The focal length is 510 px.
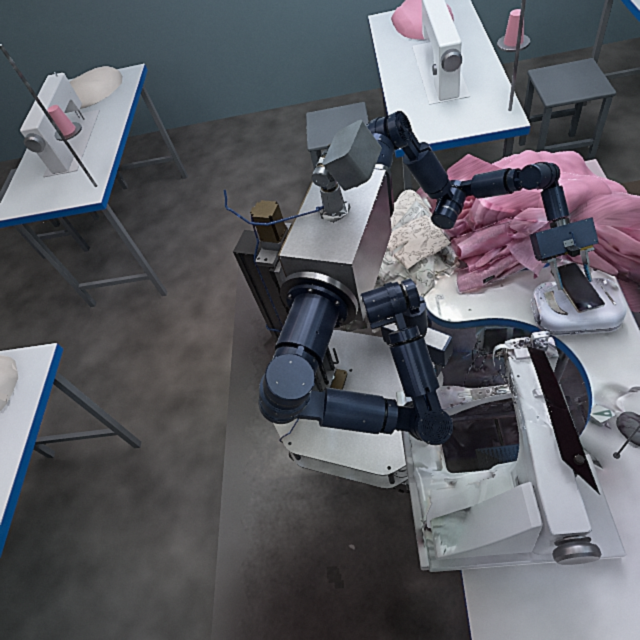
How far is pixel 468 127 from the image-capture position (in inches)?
83.35

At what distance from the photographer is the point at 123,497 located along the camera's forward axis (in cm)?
227.0

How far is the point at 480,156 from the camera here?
312.5cm

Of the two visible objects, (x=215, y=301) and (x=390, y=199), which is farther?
(x=215, y=301)

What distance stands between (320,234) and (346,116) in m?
1.964

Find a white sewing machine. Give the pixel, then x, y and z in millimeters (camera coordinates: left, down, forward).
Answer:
[467, 524], at (-325, 451, 1132)

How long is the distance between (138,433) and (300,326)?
5.634ft

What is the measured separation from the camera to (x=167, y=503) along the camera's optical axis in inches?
87.29

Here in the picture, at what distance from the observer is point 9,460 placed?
1.595m

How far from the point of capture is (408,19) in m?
2.564

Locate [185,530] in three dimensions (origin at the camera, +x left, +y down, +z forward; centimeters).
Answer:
(56.0, 87.6, 213.5)

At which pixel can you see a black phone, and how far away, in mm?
[581,290], 1408 mm

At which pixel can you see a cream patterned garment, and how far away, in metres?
(420, 245), 1.714 metres

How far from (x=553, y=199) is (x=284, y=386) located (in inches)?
37.19

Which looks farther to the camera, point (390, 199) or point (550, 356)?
point (390, 199)

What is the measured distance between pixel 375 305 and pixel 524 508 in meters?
0.515

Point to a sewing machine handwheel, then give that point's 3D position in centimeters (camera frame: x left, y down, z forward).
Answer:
[571, 545], at (-47.3, 42.4, 96.5)

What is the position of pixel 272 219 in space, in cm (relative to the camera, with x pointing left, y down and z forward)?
(11.1, -23.5, 119.8)

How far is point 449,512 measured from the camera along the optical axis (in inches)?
48.54

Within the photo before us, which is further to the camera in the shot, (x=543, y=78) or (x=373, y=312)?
(x=543, y=78)

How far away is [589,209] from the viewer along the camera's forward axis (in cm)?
154.0
